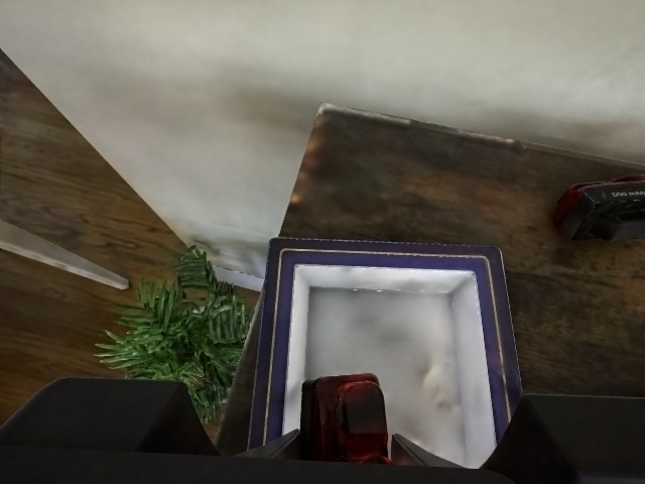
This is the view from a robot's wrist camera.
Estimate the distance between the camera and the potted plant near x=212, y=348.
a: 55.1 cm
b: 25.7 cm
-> a
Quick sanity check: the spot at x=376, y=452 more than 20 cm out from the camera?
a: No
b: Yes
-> a
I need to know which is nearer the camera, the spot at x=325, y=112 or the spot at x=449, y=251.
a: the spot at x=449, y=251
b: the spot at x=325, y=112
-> a
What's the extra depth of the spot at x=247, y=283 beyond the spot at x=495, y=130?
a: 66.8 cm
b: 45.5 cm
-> a
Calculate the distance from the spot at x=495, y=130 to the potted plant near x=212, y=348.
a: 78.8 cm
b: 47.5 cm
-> b
